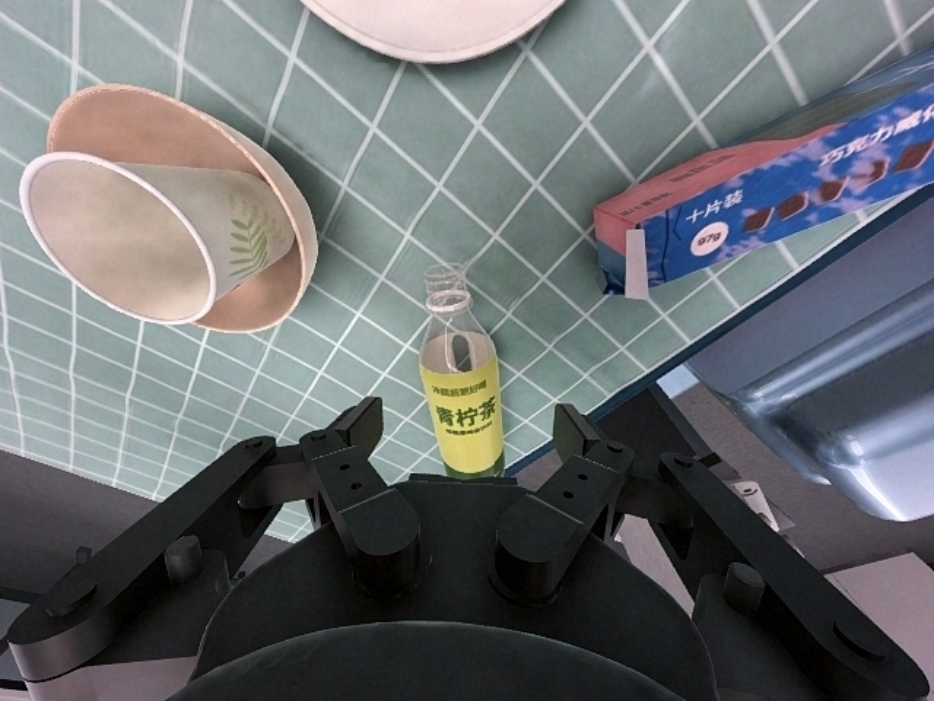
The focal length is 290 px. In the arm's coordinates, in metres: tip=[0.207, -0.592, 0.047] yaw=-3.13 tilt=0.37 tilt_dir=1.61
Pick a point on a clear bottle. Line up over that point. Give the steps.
Clear bottle: at (470, 444)
Where the gripper would land: (469, 356)
Error right in the image: about 0.003 m
Error up in the image: about -0.079 m
Image right, in the arm's axes = (cos(yaw), sin(yaw)) = (cos(-3.13), sin(-3.13)) = (-1.000, -0.012)
Image up, in the arm's axes = (-sin(yaw), cos(yaw)) = (0.012, -1.000)
Move = error right * image right + error up * image up = 0.003 * (-1.000, -0.012) + (-0.079) * (0.012, -1.000) = (-0.004, 0.079) m
Goal = tip + move = (0.207, -0.592) + (-0.004, 0.079) = (0.203, -0.513) m
Length of the move = sqrt((-0.004)^2 + 0.079^2) = 0.079 m
Lined up to begin with (within 0.02 m)? 0.079 >= 0.02, so no
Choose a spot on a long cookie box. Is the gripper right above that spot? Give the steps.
Long cookie box: at (667, 234)
Where the gripper would land: (469, 356)
Error right in the image: about 0.096 m
Error up in the image: about 0.081 m
Image right, in the arm's axes = (cos(yaw), sin(yaw)) = (cos(-3.13), sin(-3.13)) = (-1.000, -0.012)
Image up, in the arm's axes = (-sin(yaw), cos(yaw)) = (0.012, -1.000)
Move = error right * image right + error up * image up = 0.096 * (-1.000, -0.012) + 0.081 * (0.012, -1.000) = (-0.095, -0.082) m
Goal = tip + move = (0.207, -0.592) + (-0.095, -0.082) = (0.112, -0.674) m
Length of the move = sqrt((-0.095)^2 + (-0.082)^2) = 0.125 m
Lined up (within 0.02 m)? 0.125 >= 0.02, so no
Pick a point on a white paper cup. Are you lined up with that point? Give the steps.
White paper cup: at (148, 262)
Where the gripper would land: (469, 356)
Error right in the image: about -0.174 m
Error up in the image: about 0.060 m
Image right, in the arm's axes = (cos(yaw), sin(yaw)) = (cos(-3.13), sin(-3.13)) = (-1.000, -0.012)
Image up, in the arm's axes = (-sin(yaw), cos(yaw)) = (0.012, -1.000)
Move = error right * image right + error up * image up = -0.174 * (-1.000, -0.012) + 0.060 * (0.012, -1.000) = (0.175, -0.058) m
Goal = tip + move = (0.207, -0.592) + (0.175, -0.058) = (0.382, -0.650) m
Length of the move = sqrt(0.175^2 + (-0.058)^2) = 0.184 m
Lined up (within 0.02 m)? 0.184 >= 0.02, so no
